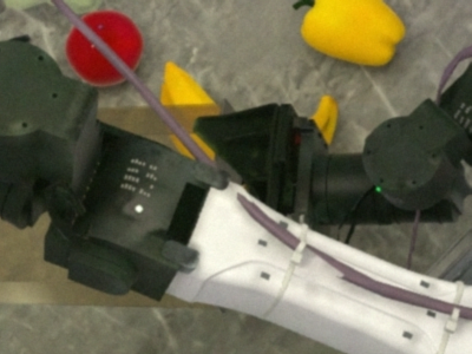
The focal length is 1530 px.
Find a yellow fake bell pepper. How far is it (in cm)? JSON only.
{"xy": [374, 38], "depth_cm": 139.7}
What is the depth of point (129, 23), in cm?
143.4
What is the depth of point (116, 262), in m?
0.85
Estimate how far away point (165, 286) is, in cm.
86.7
